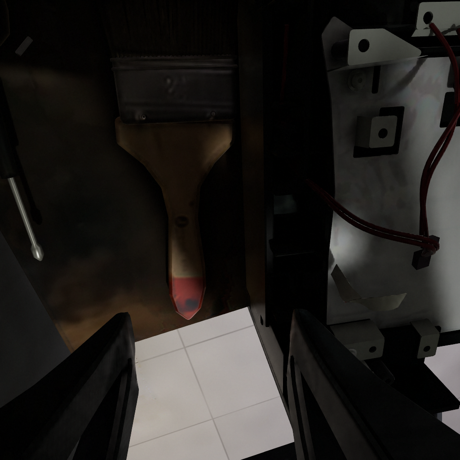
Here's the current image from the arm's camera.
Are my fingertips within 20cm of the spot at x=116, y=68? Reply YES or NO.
YES

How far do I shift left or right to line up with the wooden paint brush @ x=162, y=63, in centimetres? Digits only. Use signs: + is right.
-2.3

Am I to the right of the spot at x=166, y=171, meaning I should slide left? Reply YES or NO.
YES

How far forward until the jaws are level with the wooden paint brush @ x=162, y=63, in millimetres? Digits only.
118

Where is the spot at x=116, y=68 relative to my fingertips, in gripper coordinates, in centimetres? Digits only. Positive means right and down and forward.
(-4.4, -5.6, 11.4)

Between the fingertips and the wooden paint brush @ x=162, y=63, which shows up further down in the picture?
the fingertips

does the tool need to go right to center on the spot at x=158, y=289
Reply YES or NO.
NO

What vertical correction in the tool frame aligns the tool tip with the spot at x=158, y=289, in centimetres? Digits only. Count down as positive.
7.6

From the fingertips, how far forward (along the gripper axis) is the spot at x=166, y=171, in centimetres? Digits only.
11.3

